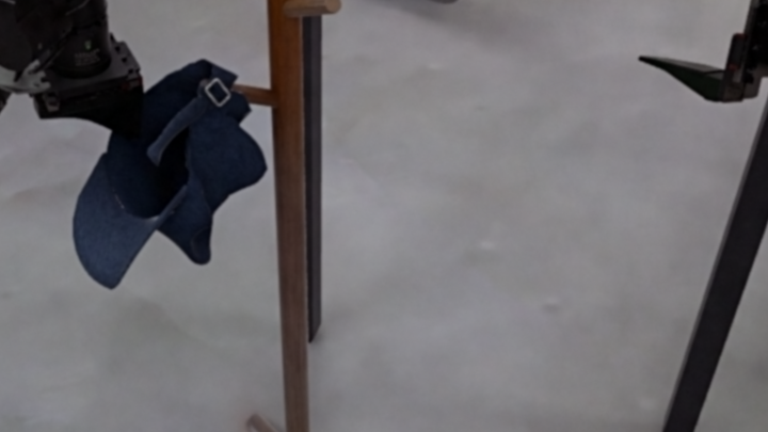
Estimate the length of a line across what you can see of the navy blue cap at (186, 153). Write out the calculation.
Physical size ≈ 23.7 cm
Edge pixels: (103, 286), (237, 74)
Size in the image = √((237 − 103)² + (286 − 74)²) = 251 px
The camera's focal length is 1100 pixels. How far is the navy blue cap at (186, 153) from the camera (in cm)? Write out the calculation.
Depth = focal length × physical size / size in the image = 1100 × 23.7 / 251 = 103.9 cm
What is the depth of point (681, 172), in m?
2.219
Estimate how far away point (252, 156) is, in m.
1.039
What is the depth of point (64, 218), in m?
2.129
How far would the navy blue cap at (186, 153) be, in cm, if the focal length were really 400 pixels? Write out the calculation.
Depth = focal length × physical size / size in the image = 400 × 23.7 / 251 = 37.8 cm
